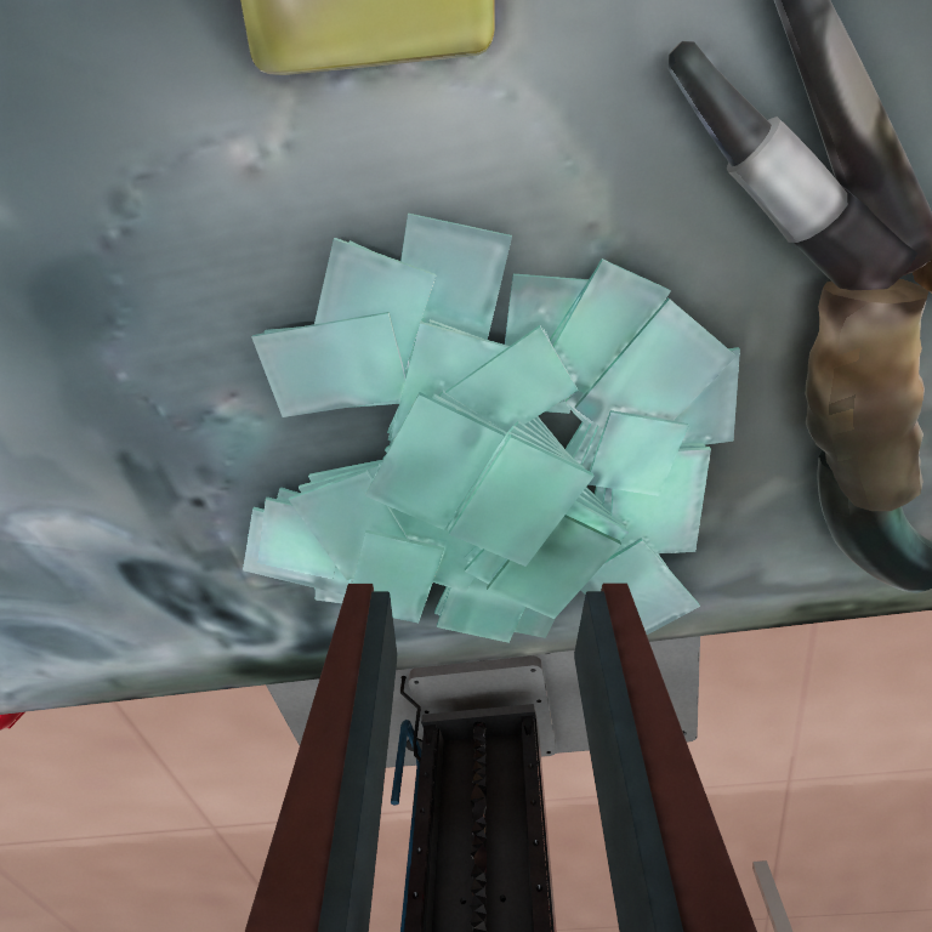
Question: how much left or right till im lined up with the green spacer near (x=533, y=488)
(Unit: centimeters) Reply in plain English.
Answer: Approximately 1.3 centimeters right.

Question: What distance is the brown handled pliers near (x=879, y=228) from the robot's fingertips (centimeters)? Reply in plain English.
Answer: 11.2 centimeters in a straight line.

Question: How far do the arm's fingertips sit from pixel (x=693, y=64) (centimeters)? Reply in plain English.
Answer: About 10.9 centimeters straight-line.

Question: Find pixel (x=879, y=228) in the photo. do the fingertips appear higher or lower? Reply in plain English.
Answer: The fingertips are lower in the photo.

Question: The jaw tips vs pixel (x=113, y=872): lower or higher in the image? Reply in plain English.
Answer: In the image, the jaw tips appear higher than pixel (x=113, y=872).

